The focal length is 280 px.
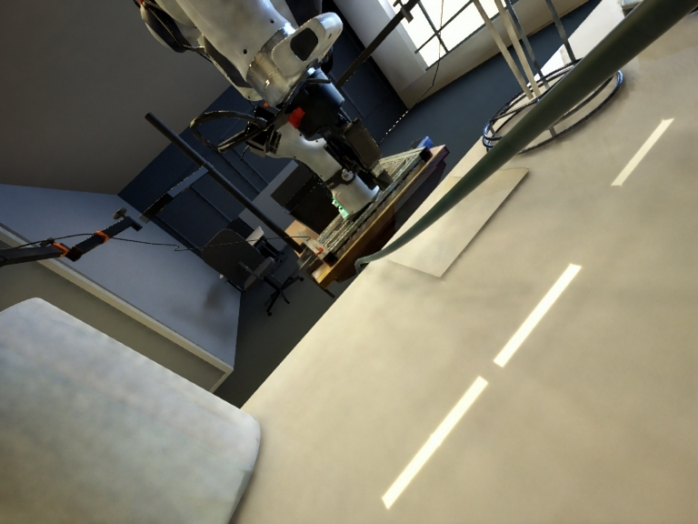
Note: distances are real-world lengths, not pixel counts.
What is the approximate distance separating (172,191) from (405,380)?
98.3 cm

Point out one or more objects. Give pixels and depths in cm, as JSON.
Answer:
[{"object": "cord", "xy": [574, 90], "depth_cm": 7.6}, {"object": "wire paper towel holder", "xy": [503, 49], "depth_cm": 37.2}]

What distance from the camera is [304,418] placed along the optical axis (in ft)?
1.079

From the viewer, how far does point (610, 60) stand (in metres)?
0.067

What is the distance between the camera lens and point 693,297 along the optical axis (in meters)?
0.160

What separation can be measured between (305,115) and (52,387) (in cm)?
37.9

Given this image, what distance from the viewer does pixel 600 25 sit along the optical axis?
485 mm

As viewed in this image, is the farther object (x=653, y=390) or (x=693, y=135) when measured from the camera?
(x=693, y=135)

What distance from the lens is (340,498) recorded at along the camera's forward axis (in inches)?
8.98

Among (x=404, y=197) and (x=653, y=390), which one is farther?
(x=404, y=197)

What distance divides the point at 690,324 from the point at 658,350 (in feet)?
0.072

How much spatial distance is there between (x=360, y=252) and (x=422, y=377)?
65.6 centimetres

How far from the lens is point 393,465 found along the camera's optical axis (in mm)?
216

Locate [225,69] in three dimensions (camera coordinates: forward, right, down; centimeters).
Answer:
(38.1, -16.9, -26.4)

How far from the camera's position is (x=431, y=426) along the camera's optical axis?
0.710ft

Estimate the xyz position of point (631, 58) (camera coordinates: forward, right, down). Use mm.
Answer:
(66, 67, -48)

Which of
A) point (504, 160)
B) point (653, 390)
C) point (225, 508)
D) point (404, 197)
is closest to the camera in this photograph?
point (504, 160)

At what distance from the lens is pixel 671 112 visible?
0.847 feet
